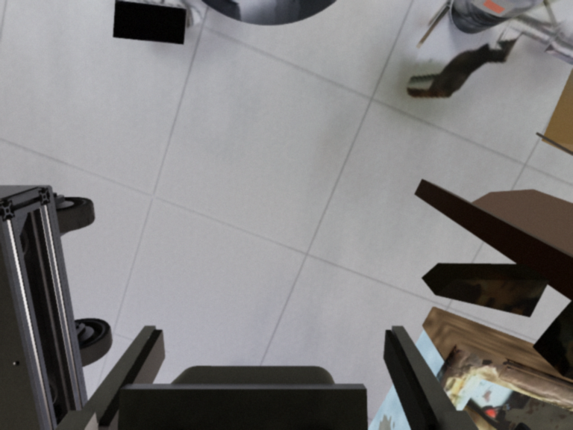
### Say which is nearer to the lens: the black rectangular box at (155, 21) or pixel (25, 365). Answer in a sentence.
The closer one is pixel (25, 365).

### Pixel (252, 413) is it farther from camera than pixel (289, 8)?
no

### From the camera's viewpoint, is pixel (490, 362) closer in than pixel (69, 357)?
yes

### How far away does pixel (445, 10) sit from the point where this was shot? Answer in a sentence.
It's 31.1 inches away.

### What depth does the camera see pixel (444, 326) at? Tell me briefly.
Somewhere near 12.8 inches.

